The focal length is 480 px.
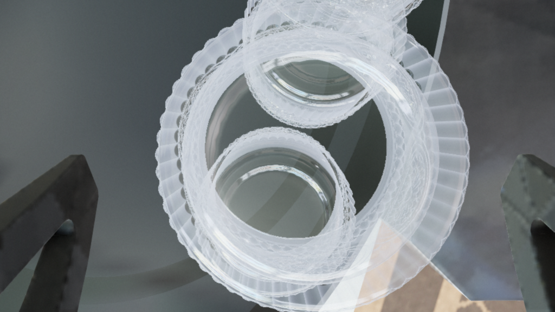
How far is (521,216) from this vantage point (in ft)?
0.354

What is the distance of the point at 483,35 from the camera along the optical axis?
481 millimetres

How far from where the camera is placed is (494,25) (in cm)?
48.1

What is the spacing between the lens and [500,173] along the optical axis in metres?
0.488

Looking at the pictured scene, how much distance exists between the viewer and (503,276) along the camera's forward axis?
49.3 centimetres

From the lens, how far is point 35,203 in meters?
0.088

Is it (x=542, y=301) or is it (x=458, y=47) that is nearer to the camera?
(x=542, y=301)

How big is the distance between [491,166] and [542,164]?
0.418m

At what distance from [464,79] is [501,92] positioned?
4.0 cm

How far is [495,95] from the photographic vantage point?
484 mm

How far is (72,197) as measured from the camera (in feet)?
0.339

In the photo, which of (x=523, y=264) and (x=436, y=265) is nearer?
(x=523, y=264)

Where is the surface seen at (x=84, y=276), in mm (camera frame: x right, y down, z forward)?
(-44, 28, 110)

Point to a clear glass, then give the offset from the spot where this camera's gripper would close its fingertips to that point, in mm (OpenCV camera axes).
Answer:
(325, 135), offset (5, -8, -13)

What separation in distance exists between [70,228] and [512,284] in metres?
0.497

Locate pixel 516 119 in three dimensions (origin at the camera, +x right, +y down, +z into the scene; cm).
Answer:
(24.2, -3.7, 48.5)

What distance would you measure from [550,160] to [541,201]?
0.447m

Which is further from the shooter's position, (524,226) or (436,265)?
(436,265)
